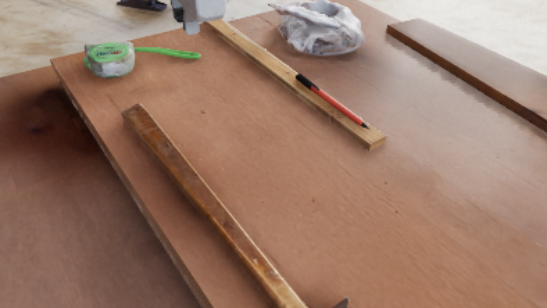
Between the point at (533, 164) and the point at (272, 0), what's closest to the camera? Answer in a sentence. The point at (533, 164) sits closer.
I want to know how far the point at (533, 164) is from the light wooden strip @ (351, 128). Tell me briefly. Roughly 26.6 centimeters in a straight line.
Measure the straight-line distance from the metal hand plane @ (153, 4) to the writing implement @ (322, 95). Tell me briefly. Roughly 73.9 centimeters.
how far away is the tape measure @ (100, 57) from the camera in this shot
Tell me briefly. Close to 61.4 centimeters.
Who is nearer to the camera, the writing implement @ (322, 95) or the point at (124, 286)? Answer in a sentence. The nearer one is the point at (124, 286).
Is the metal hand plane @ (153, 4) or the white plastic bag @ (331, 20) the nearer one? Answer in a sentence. The white plastic bag sits closer.
